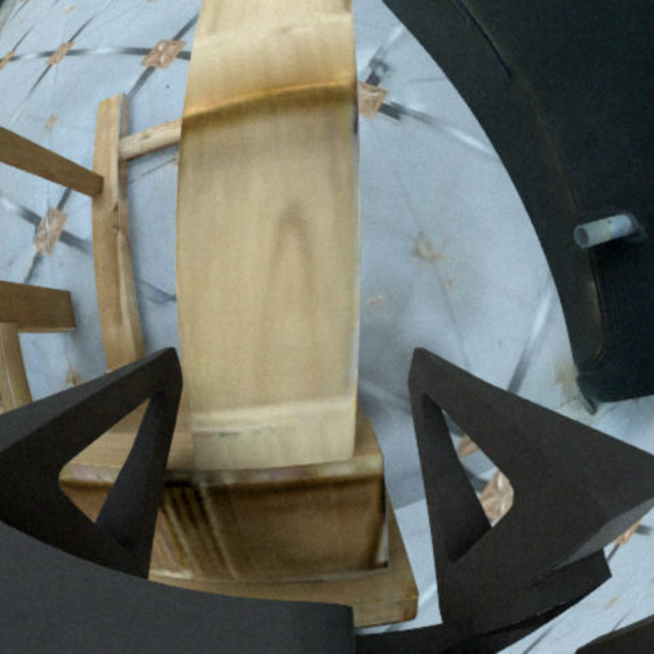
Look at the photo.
gripper pushed 250 mm where it points... still short of the grey pipe stub at [583, 237]?
A) No B) Yes
Answer: A
Lateral offset, tool tip to the grey pipe stub at [583, 237]?
A) 262 mm left B) 262 mm right
Answer: B
What's the spacing between the jaw tips and the point at [27, 312]?
A) 394 mm B) 276 mm C) 193 mm
Answer: A
Tell me the sideways offset of the point at [192, 150] relative to the end effector.
A) 25 mm left B) 25 mm right
Answer: A
